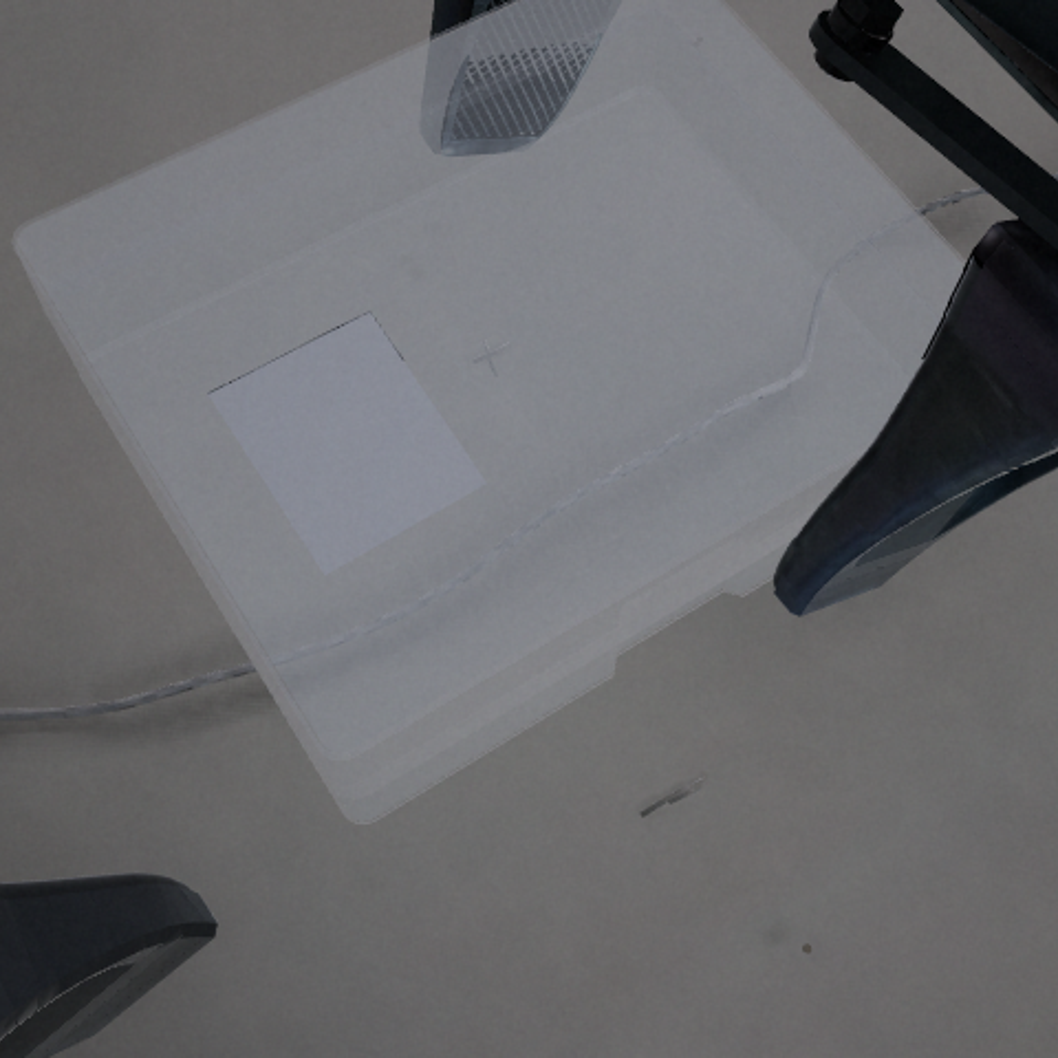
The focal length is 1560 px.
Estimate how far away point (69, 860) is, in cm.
28.0
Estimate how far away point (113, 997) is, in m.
0.158
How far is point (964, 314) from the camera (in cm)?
17.0
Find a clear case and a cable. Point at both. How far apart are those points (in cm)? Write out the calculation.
Clear case: at (419, 281), depth ≈ 20.9 cm
Cable: at (184, 684), depth ≈ 29.0 cm
Difference in the image plane ≈ 8.3 cm
Depth difference = 29.0 − 20.9 = 8.1 cm
Total distance = √(difference in the image plane² + depth difference²) = √(8.3² + 8.1²) = 11.6 cm
